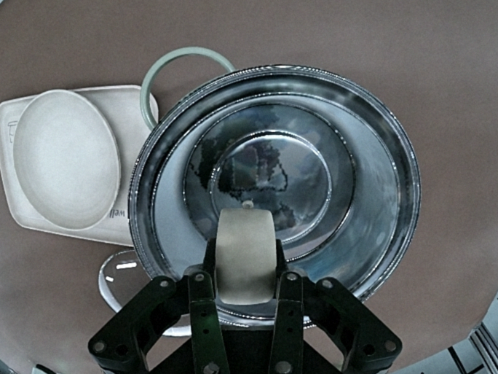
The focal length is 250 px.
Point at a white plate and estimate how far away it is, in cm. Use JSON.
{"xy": [72, 170], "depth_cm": 28.3}
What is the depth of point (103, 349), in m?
0.079
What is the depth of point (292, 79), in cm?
13.5
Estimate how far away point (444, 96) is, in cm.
24.2
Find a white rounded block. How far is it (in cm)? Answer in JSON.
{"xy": [240, 278], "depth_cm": 13.4}
